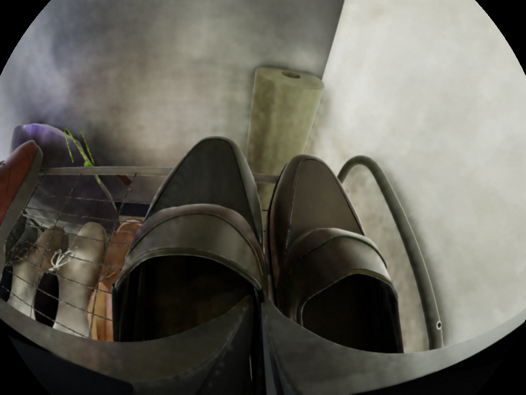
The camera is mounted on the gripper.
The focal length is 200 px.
The shoe rack at [379, 173]: left or right of the hand?
(a) left
(b) right
Answer: b
Along the approach vector, what's the offset from the TCP to the shoe rack at [379, 173]?
(a) 25mm
(b) 53mm
(c) 11mm
(d) 115mm
Answer: d
Figure out if the end effector must move up or down in its own image frame to point at the shoe rack at [379, 173].
(a) up
(b) down
Answer: a
